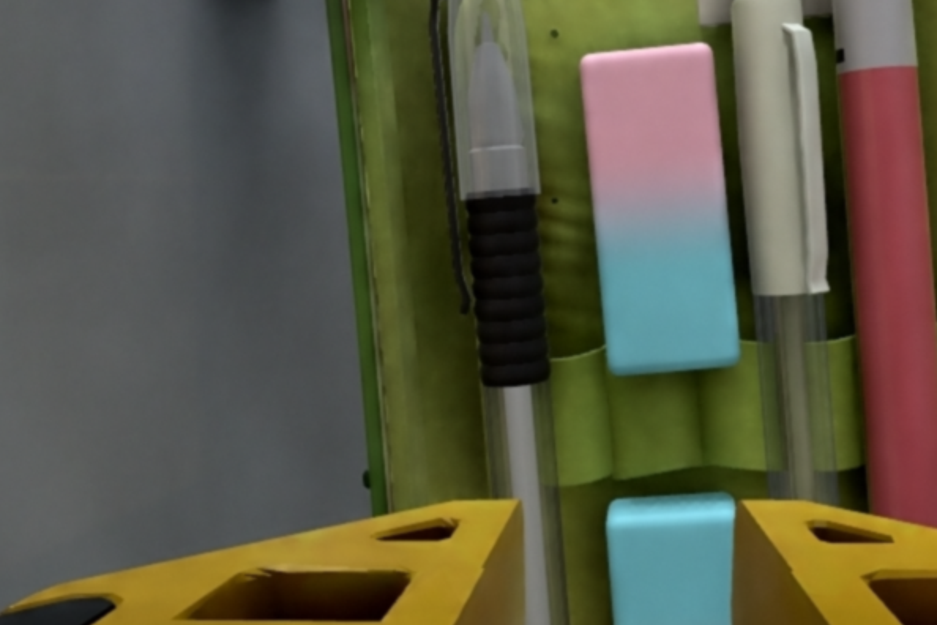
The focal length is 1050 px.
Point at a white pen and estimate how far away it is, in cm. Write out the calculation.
Location: (781, 202)
Opposite edges: (744, 213), (824, 209)
Apparent span = sqrt((824 - 744)**2 + (213 - 209)**2) = 80 px
Physical span ~ 1.2 cm
Distance = focal length * physical span / apparent span = 1050 * 1.2 / 80 = 15.8 cm
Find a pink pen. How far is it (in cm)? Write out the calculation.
Location: (922, 491)
Opposite edges: (848, 248), (930, 242)
Apparent span = sqrt((930 - 848)**2 + (248 - 242)**2) = 82 px
Physical span ~ 1.2 cm
Distance = focal length * physical span / apparent span = 1050 * 1.2 / 82 = 15.4 cm
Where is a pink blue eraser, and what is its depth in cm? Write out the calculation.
Location: (636, 212)
Opposite edges: (645, 48), (675, 370)
Apparent span = sqrt((675 - 645)**2 + (370 - 48)**2) = 323 px
Physical span ~ 4.7 cm
Distance = focal length * physical span / apparent span = 1050 * 4.7 / 323 = 15.3 cm
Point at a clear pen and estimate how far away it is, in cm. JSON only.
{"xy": [481, 46], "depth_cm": 15.3}
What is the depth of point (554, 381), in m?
0.161
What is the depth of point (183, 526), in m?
0.630
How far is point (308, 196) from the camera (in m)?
0.622
